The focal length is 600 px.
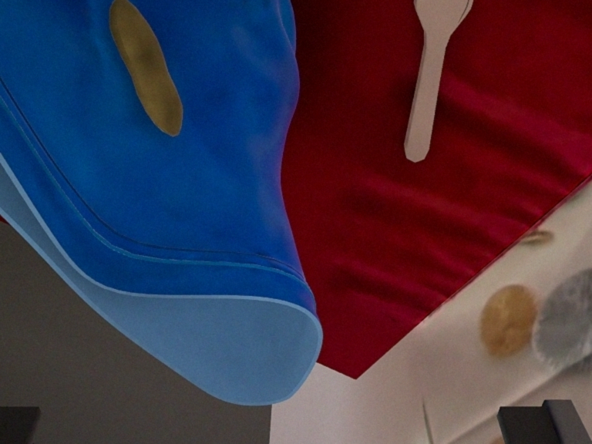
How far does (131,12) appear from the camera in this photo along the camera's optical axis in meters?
0.186

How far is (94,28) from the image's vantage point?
17.6 centimetres

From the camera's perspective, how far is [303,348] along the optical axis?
0.182m

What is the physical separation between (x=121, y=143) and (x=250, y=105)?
0.239 ft

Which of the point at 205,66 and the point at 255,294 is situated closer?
the point at 255,294

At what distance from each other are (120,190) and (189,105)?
0.184 ft

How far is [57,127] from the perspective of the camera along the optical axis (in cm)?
15.4

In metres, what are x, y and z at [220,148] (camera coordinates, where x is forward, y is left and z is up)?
(0.212, 0.027, 0.026)

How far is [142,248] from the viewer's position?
163 mm

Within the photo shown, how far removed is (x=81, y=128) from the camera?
165mm

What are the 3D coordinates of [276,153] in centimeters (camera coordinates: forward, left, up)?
(24.5, 0.8, 2.8)

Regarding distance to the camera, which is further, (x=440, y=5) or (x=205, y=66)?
(x=440, y=5)

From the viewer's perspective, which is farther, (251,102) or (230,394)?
(251,102)

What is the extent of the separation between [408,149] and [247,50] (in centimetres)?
18.1

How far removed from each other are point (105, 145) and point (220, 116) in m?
0.061

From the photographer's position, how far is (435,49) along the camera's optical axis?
0.361 metres

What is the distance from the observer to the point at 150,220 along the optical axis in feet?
0.565

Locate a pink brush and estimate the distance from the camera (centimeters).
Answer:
(438,17), 34.9 centimeters
